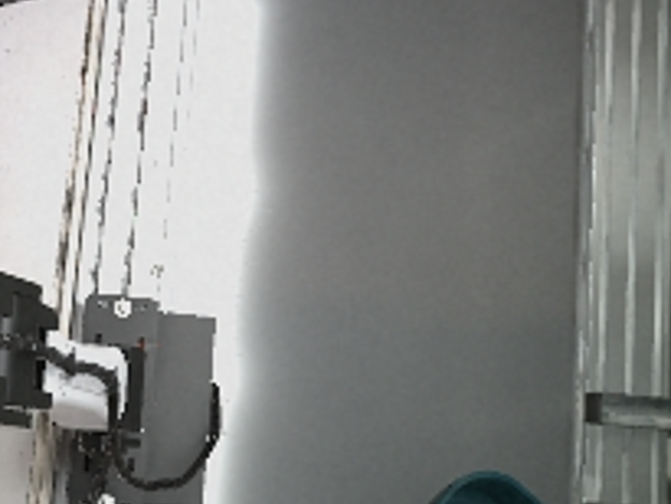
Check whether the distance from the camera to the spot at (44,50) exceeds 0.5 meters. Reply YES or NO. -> YES
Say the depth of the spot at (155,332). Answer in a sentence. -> The picture puts the spot at (155,332) at a depth of 1.136 meters.
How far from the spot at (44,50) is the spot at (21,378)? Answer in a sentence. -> distance from the spot at (21,378) to the spot at (44,50) is roughly 0.525 meters
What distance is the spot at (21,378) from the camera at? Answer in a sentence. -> The spot at (21,378) has a depth from the camera of 0.737 meters.
